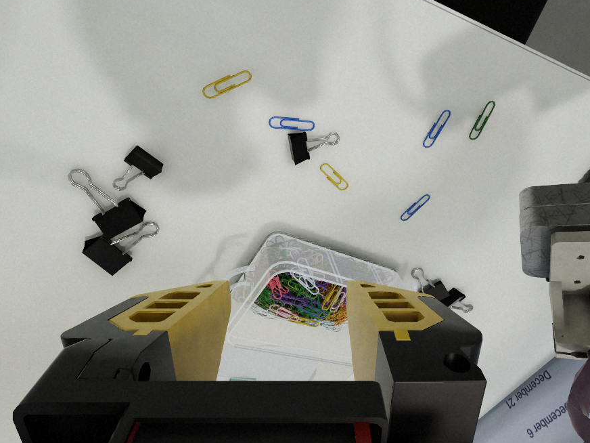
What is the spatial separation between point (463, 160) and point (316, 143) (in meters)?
0.117

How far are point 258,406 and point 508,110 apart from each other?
277mm

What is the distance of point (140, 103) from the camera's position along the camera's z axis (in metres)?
0.230

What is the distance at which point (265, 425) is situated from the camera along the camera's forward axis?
0.073 m

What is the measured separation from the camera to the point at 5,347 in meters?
0.343

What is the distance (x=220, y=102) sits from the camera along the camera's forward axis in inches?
9.32

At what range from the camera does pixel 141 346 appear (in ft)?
0.300

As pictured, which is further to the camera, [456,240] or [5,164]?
[456,240]

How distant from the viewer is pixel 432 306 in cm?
12.0

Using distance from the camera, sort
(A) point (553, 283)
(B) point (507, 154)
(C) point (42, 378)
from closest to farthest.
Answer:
(C) point (42, 378) < (A) point (553, 283) < (B) point (507, 154)

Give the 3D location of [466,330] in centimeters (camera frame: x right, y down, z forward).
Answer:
(4.3, 2.7, 9.8)

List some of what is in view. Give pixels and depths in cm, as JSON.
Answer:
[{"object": "black binder clip", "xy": [452, 298], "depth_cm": 39.5}]

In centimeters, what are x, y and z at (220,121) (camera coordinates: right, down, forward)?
(-4.6, -6.2, 24.4)

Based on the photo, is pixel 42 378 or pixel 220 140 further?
pixel 220 140

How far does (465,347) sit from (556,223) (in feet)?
0.310

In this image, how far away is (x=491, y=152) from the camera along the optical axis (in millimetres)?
294

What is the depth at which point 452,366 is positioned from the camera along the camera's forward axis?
0.306 feet

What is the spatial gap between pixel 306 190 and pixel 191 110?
97mm
